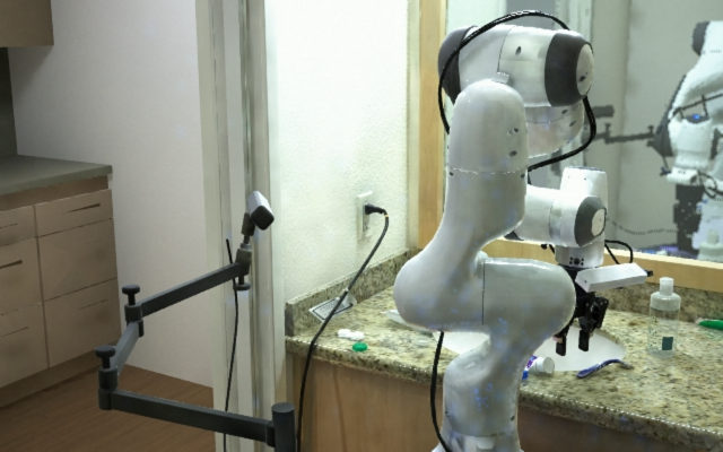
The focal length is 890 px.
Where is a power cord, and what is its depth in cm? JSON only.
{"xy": [380, 210], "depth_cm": 213.1}
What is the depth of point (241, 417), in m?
1.00
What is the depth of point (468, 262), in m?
1.20
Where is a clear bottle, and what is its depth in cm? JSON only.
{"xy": [660, 307], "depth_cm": 178.3}
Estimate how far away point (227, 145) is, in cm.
185.5
